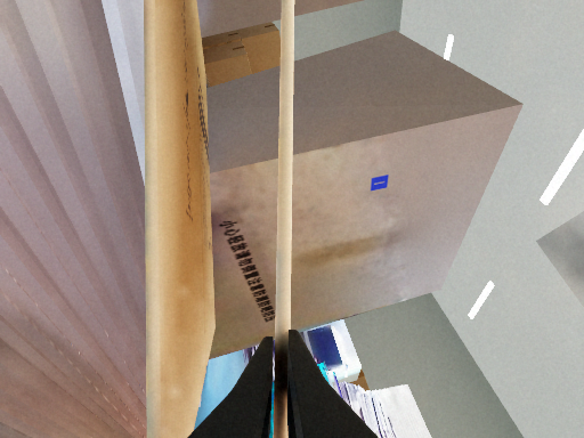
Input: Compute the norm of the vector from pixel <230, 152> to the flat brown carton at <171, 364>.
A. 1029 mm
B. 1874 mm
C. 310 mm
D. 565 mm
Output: D. 565 mm
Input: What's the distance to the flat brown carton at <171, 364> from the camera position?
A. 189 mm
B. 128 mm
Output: B. 128 mm
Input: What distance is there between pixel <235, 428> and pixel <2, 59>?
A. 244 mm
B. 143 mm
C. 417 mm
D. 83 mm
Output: B. 143 mm
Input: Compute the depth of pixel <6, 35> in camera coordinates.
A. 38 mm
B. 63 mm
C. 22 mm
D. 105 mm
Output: D. 105 mm
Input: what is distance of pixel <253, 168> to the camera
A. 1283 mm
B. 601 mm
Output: B. 601 mm
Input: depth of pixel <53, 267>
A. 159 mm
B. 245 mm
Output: A. 159 mm
